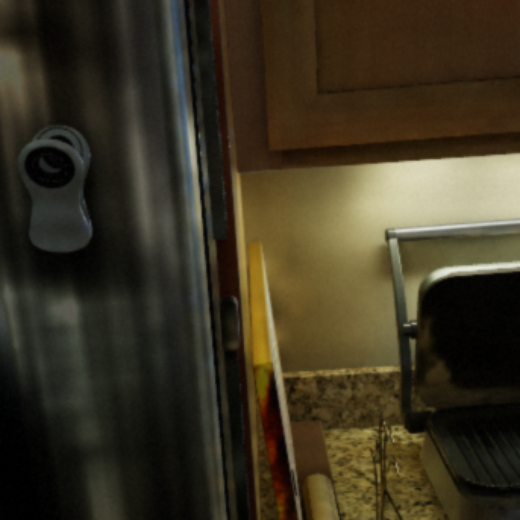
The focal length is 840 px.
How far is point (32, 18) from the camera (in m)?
0.448
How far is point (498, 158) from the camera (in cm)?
124.2
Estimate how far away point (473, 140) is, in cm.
94.7
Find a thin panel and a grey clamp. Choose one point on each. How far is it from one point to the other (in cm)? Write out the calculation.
Thin panel: pixel (287, 494), depth ≈ 84.9 cm
Grey clamp: pixel (49, 225), depth ≈ 46.0 cm
Gap in the image plane ≈ 28.3 cm
Depth gap = 84.9 - 46.0 = 38.9 cm
Straight-line distance = √(gap in the image plane² + depth gap²) = √(28.3² + 38.9²) = 48.1 cm
